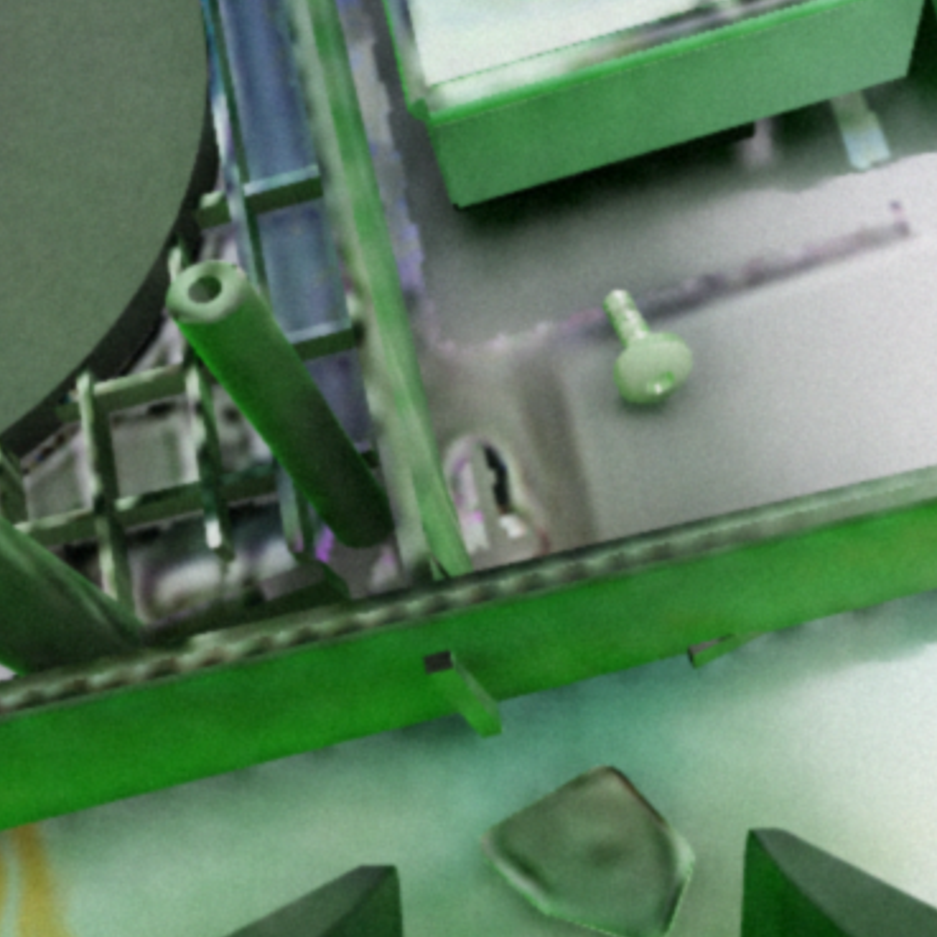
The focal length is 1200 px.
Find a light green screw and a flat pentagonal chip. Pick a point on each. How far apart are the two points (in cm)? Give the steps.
Light green screw: at (642, 380), depth: about 11.3 cm
Flat pentagonal chip: at (599, 861), depth: about 10.7 cm
Offset in the image plane: about 4.4 cm
Depth offset = 11.3 - 10.7 = 0.6 cm
Total distance = sqrt(offset in the image plane^2 + depth offset^2) = sqrt(4.4^2 + 0.6^2) = 4.4 cm
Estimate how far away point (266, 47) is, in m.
0.13
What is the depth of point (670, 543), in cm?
7.9
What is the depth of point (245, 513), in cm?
11.9
